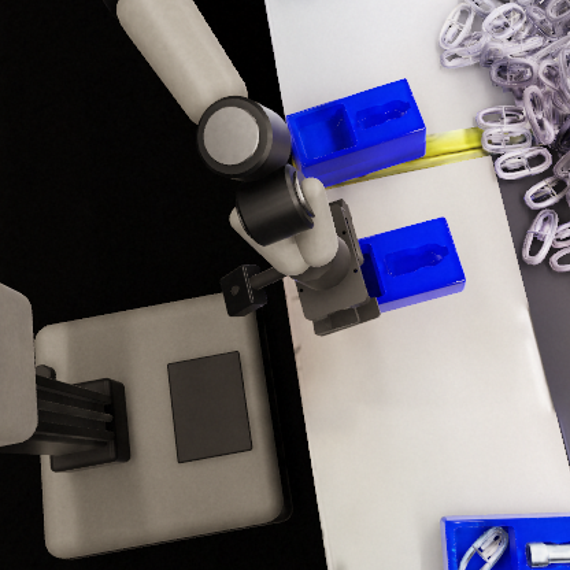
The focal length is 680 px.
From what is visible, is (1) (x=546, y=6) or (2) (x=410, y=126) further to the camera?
(1) (x=546, y=6)

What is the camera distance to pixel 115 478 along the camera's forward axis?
1.361 metres

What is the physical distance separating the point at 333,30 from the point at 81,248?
3.231ft

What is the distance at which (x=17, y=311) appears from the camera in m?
0.755

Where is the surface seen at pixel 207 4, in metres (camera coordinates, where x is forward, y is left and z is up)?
(1.865, 0.209, 0.764)

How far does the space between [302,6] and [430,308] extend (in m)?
0.483

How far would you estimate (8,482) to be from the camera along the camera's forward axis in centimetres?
159.1

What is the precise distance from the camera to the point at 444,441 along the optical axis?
0.803 metres

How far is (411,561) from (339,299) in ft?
1.115

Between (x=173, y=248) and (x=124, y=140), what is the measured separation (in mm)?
333

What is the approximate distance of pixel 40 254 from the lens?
173.1 cm

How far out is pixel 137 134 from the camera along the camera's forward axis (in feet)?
5.860

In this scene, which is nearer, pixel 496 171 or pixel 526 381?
pixel 526 381

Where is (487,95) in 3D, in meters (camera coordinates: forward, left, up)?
(0.913, -0.276, 0.258)

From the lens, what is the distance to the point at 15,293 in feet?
2.510

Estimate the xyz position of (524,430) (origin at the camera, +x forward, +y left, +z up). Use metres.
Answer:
(0.795, -0.283, -0.173)

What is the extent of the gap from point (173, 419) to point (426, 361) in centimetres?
69.2

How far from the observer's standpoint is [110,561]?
1.517 meters

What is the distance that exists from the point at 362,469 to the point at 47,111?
4.685 feet

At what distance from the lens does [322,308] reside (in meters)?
0.651
